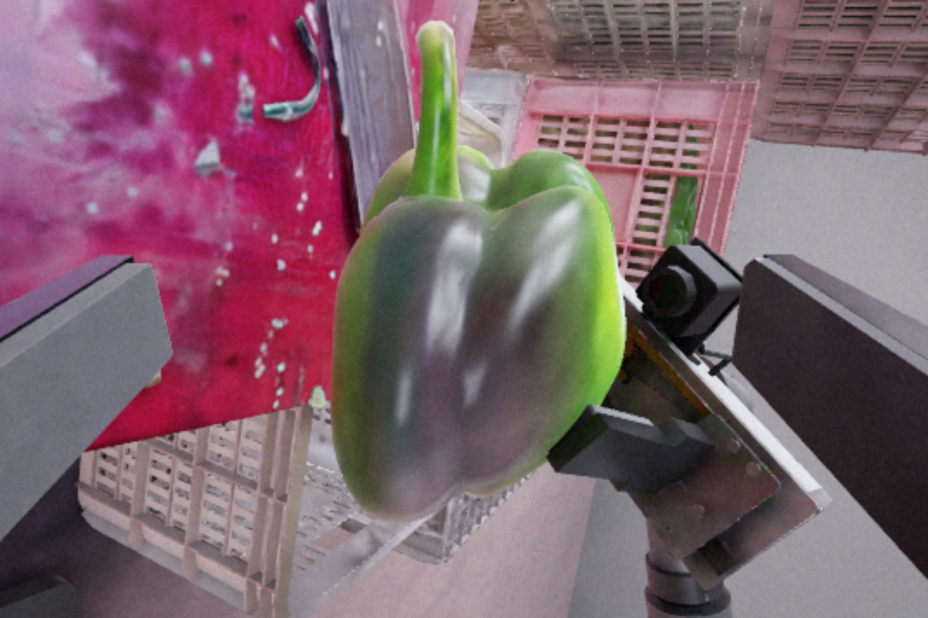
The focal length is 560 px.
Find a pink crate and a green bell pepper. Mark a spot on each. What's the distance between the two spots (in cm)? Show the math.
Pink crate: at (724, 158), depth ≈ 67.1 cm
Green bell pepper: at (461, 314), depth ≈ 9.2 cm
Offset across the image ≈ 34.7 cm
Depth offset = 67.1 - 9.2 = 57.9 cm
Straight-line distance = sqrt(offset across the image^2 + depth offset^2) = sqrt(34.7^2 + 57.9^2) = 67.5 cm
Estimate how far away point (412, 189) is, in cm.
11.7
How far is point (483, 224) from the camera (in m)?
0.107
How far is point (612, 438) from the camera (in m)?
0.120
